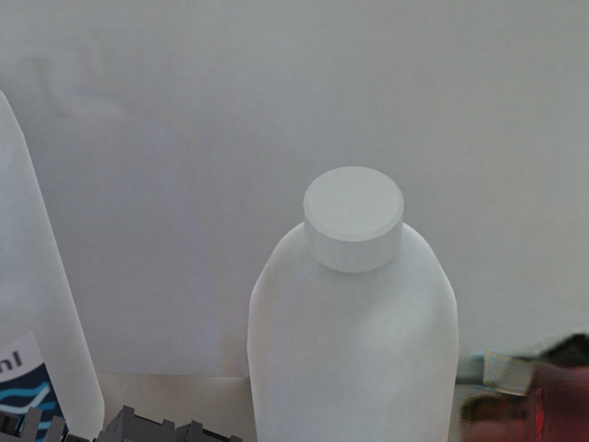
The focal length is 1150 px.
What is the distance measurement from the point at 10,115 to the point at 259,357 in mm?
154

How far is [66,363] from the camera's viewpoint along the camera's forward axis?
1.829 feet

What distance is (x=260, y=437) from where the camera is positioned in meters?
0.434

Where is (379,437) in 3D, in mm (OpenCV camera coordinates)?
(29, 73, 389)

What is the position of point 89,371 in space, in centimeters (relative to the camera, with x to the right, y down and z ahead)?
(-10.5, 7.7, 59.2)

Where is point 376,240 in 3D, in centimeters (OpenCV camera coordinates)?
(2.5, 0.6, 34.6)

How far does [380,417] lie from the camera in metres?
0.381

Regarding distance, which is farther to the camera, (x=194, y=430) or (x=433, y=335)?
(x=194, y=430)

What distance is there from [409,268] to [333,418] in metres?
0.057

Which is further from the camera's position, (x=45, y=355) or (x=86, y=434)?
(x=86, y=434)

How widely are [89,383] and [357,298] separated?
0.891 ft

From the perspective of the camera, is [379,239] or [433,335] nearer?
[379,239]

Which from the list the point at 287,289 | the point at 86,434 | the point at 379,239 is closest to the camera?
the point at 379,239

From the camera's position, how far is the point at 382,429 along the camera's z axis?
0.385m

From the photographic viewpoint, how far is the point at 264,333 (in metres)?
0.381

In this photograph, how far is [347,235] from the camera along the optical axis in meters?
0.344

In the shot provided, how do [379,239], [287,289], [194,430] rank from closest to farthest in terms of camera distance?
[379,239]
[287,289]
[194,430]

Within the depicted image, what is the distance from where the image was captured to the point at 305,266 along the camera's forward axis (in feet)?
1.198

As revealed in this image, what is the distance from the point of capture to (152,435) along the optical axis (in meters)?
0.496

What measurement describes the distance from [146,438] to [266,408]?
0.339 ft

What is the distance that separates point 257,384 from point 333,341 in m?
0.049

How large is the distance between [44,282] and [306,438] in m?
0.172

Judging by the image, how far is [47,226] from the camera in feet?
1.675
